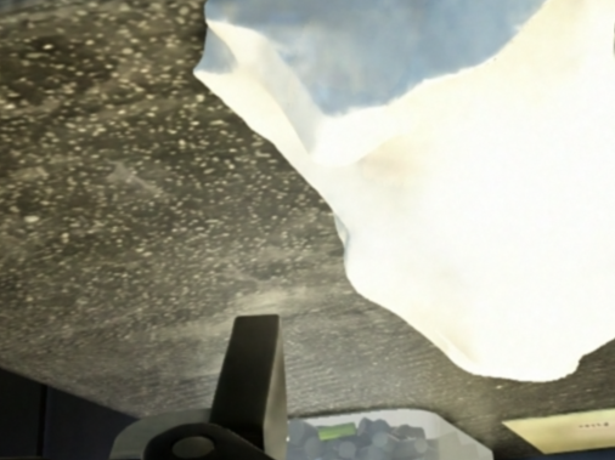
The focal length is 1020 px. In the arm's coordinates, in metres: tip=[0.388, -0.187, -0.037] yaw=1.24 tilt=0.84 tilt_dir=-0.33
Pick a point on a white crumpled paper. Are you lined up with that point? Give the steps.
White crumpled paper: pixel (432, 126)
Where the gripper would land, going straight down: (509, 60)
Offset right in the picture ≈ -0.014 m
Offset up in the picture ≈ -0.014 m
Picture right, in the arm's axes = (cos(yaw), sin(yaw)) = (cos(1.24), sin(1.24)) = (0.325, 0.946)
Picture up, in the arm's axes = (-sin(yaw), cos(yaw)) = (-0.946, 0.325)
Move = offset right × picture right + offset up × picture up = -0.014 × (0.325, 0.946) + (-0.014) × (-0.946, 0.325) = (0.009, -0.018) m
New position = tip + move = (0.388, -0.187) + (0.009, -0.018) = (0.397, -0.205) m
Distance to move = √(0.009² + (-0.018)²) = 0.02012 m
Lined up (within 0.02 m)? 0.02012 ≥ 0.02, so no
